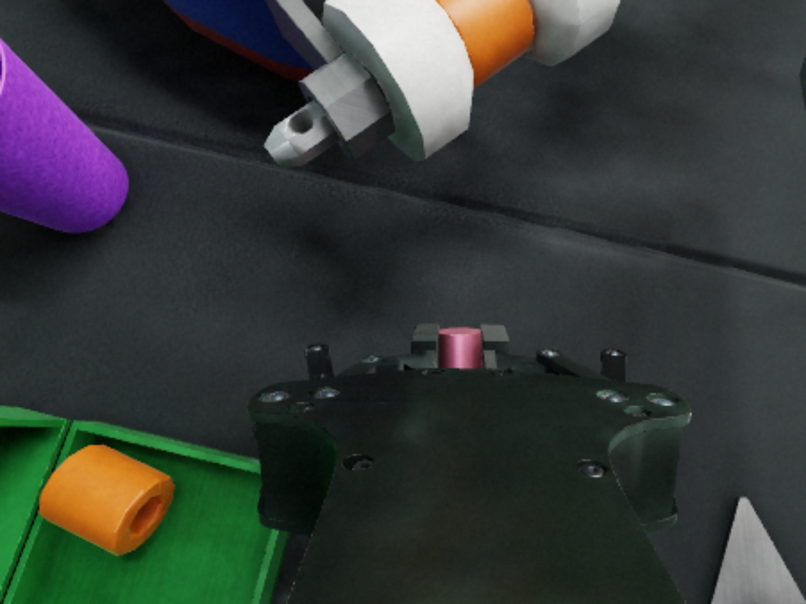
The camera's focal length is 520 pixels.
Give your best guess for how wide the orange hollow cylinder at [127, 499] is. Around 4.3 centimetres
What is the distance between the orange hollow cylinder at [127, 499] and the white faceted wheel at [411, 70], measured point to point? Around 18.0 centimetres
